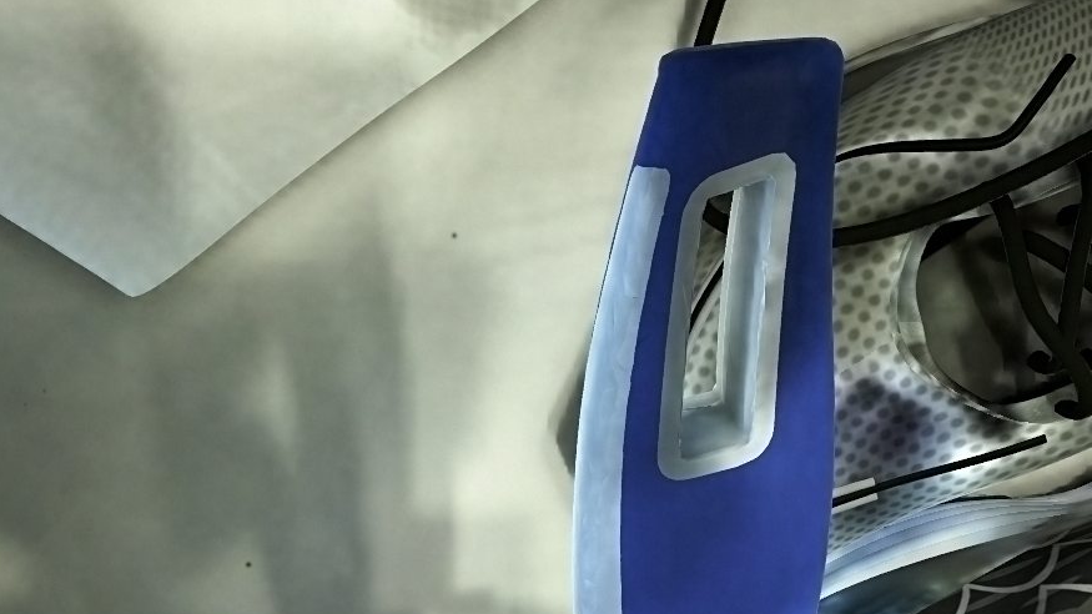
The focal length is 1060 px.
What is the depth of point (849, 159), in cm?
23.5
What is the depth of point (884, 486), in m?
0.25
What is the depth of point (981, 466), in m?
0.24
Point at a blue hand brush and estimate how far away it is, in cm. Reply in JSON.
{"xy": [668, 540], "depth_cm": 11.7}
